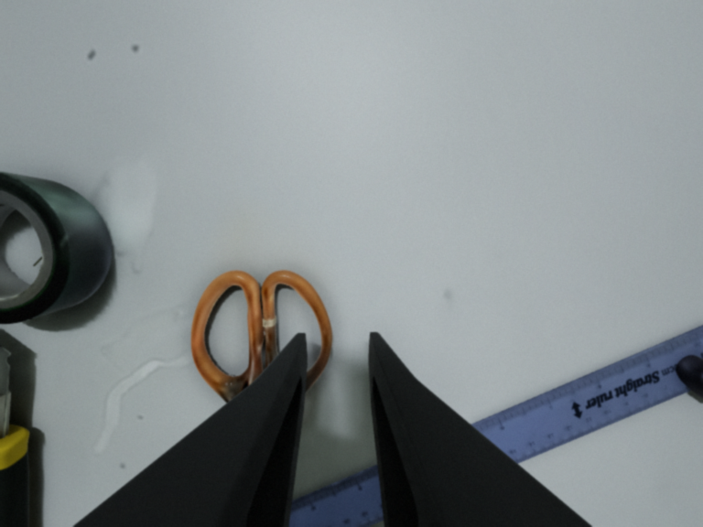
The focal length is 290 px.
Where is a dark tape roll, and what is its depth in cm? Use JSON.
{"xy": [77, 248], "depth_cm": 11.2}
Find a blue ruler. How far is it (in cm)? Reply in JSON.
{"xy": [632, 380], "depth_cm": 14.3}
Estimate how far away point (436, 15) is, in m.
0.119
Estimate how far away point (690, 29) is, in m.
0.123
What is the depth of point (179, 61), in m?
0.119
